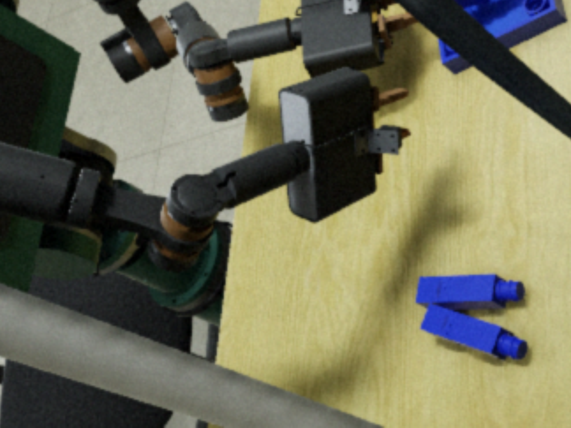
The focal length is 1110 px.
[INFO] the blue table leg @ (478, 289) grip opening: 1.5 inches
